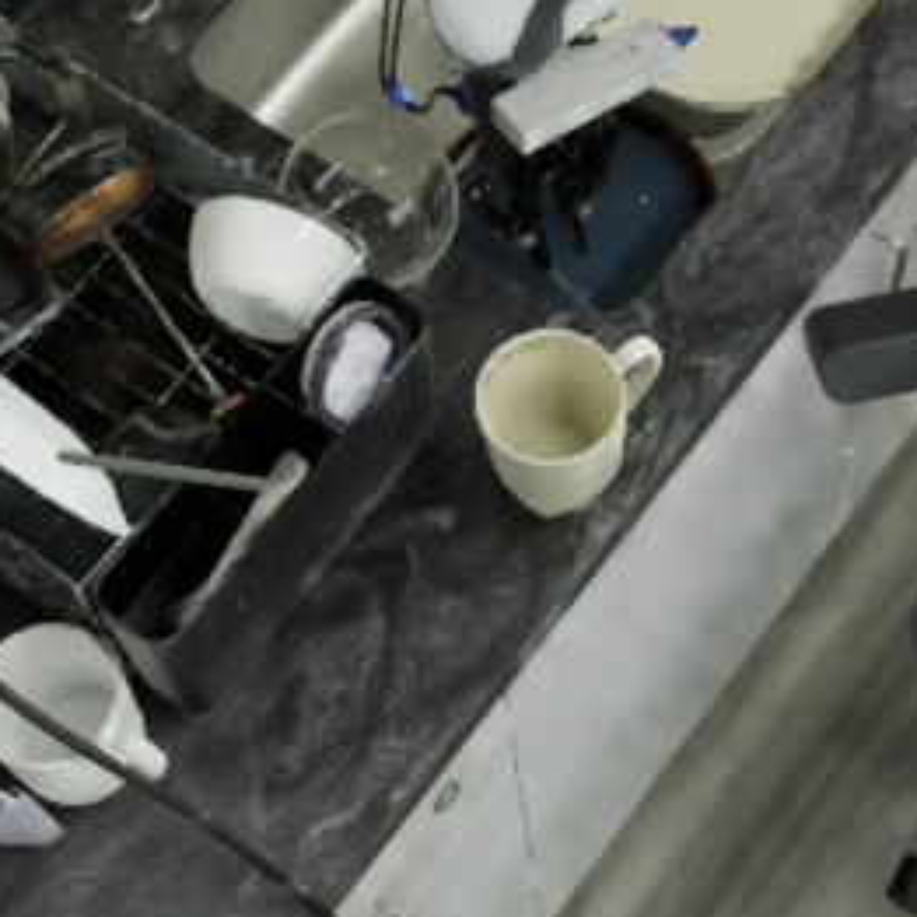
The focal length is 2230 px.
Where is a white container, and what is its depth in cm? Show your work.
Location: (229, 250)
Endpoints: (192, 233), (321, 298)
Span in the image = sqrt((321 - 192)^2 + (298 - 233)^2) = 144 px
Physical span: about 9.1 cm
Depth = focal length * physical span / span in the image = 2230 * 9.1 / 144 = 140.9 cm
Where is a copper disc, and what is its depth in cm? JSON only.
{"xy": [85, 180], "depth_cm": 137.0}
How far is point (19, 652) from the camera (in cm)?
134.9
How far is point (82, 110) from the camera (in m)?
1.438
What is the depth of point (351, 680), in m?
1.407
